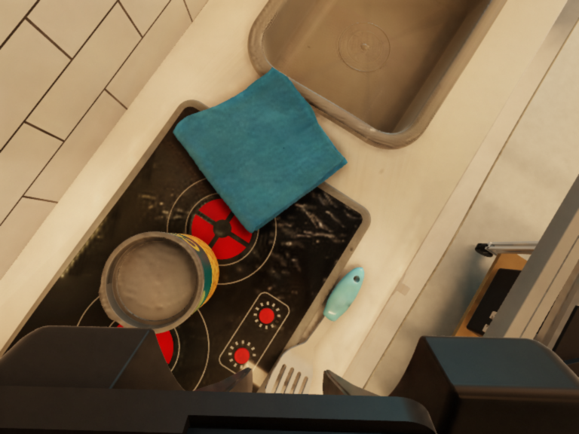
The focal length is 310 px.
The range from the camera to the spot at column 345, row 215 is 10.5 in.
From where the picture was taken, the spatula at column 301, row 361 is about 9.9 in away.
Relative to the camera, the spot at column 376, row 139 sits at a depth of 10.7 in.
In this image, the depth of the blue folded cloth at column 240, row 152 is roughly 10.2 in.
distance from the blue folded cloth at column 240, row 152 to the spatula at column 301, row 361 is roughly 7.0 in
